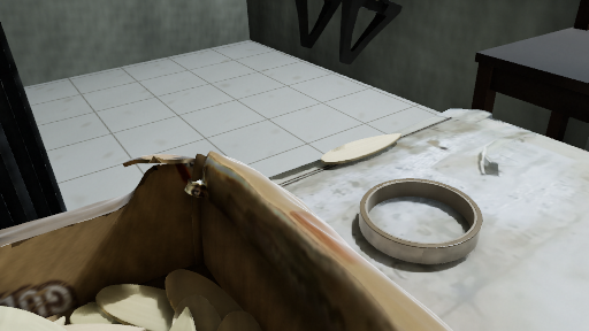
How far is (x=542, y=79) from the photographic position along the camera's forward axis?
3.601ft

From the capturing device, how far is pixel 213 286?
0.986 feet

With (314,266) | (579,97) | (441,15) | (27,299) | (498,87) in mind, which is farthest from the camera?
(441,15)

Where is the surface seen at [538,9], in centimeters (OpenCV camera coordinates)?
(83.9, -53.5, 156.6)

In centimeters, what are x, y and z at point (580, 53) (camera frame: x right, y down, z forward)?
(74.7, -29.3, 119.3)

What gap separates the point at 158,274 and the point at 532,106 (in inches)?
67.24

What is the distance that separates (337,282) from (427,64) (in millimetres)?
1995

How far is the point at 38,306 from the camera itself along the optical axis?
300 mm

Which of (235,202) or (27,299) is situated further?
(27,299)

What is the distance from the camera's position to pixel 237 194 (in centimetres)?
26.5

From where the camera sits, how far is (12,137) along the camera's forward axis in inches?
26.20

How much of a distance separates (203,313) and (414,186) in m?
0.22

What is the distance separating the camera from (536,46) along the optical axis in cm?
126.2

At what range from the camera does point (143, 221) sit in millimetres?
313

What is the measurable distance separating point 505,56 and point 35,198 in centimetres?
112.2

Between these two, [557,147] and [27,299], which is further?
[557,147]

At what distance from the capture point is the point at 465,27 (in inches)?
71.72
